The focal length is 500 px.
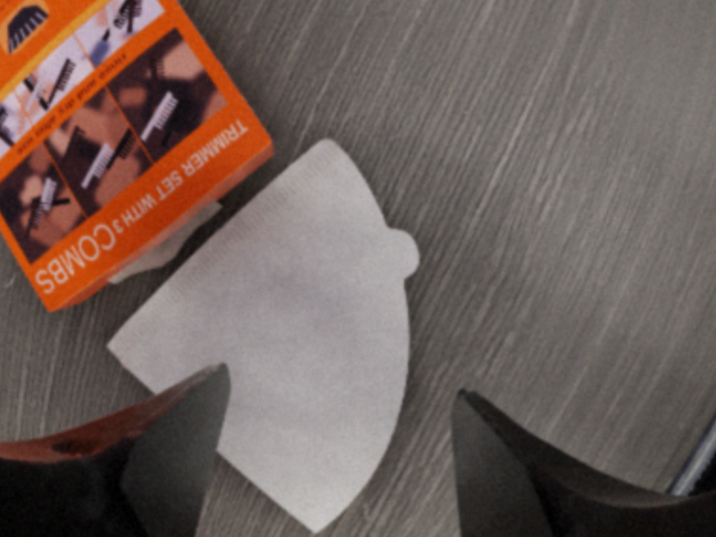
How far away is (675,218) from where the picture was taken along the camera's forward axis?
17.6 centimetres

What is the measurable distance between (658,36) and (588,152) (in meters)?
0.07

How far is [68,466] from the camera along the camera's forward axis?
59mm

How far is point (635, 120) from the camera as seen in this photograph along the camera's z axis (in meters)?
0.17

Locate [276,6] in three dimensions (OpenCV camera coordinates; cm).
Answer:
(-2.9, -9.7, 16.4)

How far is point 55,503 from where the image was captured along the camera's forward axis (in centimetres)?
5.4

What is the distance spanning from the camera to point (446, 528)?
195 millimetres

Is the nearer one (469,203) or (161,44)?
(161,44)

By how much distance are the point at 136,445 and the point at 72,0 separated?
154mm

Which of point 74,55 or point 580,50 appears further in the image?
point 580,50

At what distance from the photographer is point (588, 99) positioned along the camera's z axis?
170 millimetres

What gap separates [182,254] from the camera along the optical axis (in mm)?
176

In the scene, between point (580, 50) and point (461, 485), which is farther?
point (580, 50)

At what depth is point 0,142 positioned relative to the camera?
145 mm

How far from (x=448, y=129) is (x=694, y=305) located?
13.0 cm

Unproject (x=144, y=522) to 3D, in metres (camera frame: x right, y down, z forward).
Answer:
(-0.041, 0.048, 0.080)

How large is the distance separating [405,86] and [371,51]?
1.7 centimetres
